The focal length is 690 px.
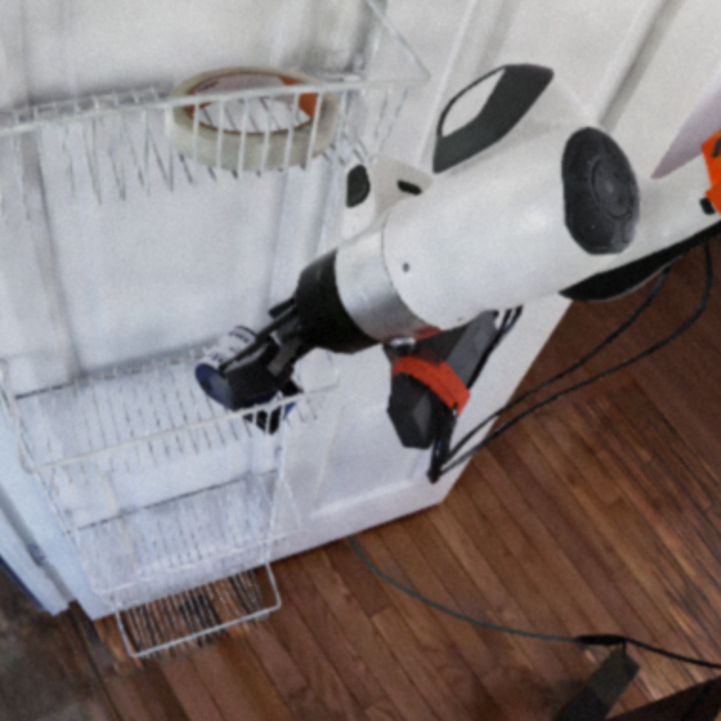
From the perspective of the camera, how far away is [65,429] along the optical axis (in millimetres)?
691

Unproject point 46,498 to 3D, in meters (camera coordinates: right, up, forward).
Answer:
(-0.380, -0.157, 0.766)

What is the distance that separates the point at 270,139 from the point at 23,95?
17.8cm

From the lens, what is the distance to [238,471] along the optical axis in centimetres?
95.8

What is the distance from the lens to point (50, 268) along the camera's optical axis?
0.521m

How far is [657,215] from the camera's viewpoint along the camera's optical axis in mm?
421

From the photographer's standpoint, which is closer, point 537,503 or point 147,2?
point 147,2

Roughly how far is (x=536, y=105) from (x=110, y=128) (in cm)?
28.1

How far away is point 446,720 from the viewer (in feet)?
3.936

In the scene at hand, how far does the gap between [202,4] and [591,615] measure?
138.8 centimetres

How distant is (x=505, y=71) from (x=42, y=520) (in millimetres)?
754

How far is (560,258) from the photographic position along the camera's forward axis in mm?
337

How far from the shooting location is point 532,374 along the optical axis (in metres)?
1.758

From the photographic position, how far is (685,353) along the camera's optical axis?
192.3 cm

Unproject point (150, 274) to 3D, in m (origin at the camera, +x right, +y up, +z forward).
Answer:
(-0.180, 0.074, 0.575)

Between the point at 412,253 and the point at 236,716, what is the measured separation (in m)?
1.068

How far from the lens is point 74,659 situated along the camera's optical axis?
1.152 meters

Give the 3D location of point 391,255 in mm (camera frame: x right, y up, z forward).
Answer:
(18, 61, 400)

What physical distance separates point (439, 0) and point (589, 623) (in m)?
1.305
